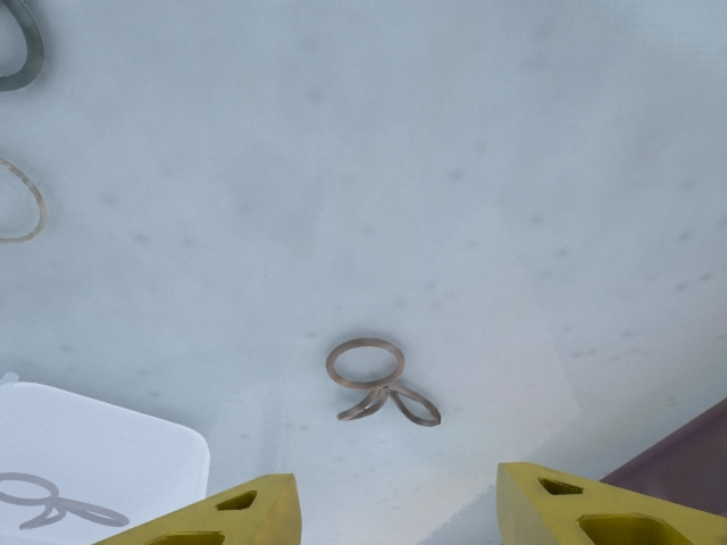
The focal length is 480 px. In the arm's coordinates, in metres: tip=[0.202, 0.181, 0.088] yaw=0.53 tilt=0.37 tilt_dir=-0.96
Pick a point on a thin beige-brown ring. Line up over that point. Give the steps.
Thin beige-brown ring: pixel (41, 201)
Where the gripper would land: (383, 346)
Offset right in the image ≈ -0.058 m
Offset up in the image ≈ 0.048 m
Image right, in the arm's axes = (cos(yaw), sin(yaw)) = (cos(0.53), sin(0.53)) = (0.863, 0.506)
Image up, in the arm's axes = (-sin(yaw), cos(yaw)) = (-0.506, 0.863)
Move = offset right × image right + offset up × image up = -0.058 × (0.863, 0.506) + 0.048 × (-0.506, 0.863) = (-0.074, 0.012) m
Goal = tip + move = (0.202, 0.181) + (-0.074, 0.012) = (0.128, 0.193) m
Distance to move = √((-0.074)² + 0.012²) = 0.075 m
Lined up before moving (within 0.02 m)? 0.075 ≥ 0.02, so no
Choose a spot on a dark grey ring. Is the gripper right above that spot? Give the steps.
Dark grey ring: pixel (34, 52)
Where the gripper would land: (383, 346)
Offset right in the image ≈ -0.045 m
Offset up in the image ≈ 0.072 m
Image right, in the arm's axes = (cos(yaw), sin(yaw)) = (cos(0.53), sin(0.53)) = (0.863, 0.506)
Image up, in the arm's axes = (-sin(yaw), cos(yaw)) = (-0.506, 0.863)
Move = offset right × image right + offset up × image up = -0.045 × (0.863, 0.506) + 0.072 × (-0.506, 0.863) = (-0.075, 0.039) m
Goal = tip + move = (0.202, 0.181) + (-0.075, 0.039) = (0.127, 0.220) m
Distance to move = √((-0.075)² + 0.039²) = 0.085 m
Lined up (within 0.02 m)? 0.085 ≥ 0.02, so no
